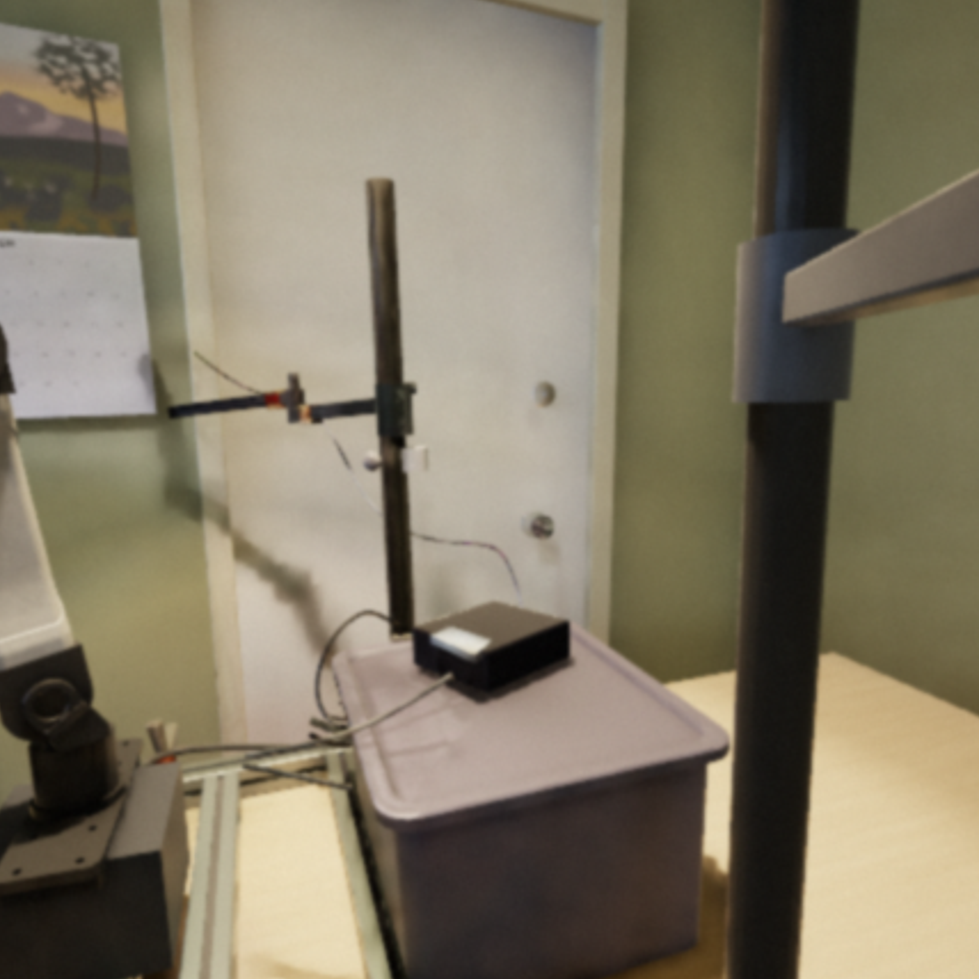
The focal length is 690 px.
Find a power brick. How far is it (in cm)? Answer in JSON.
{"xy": [534, 641], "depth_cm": 70.2}
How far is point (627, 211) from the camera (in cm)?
157.2
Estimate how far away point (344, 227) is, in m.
1.343
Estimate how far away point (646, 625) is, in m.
1.797
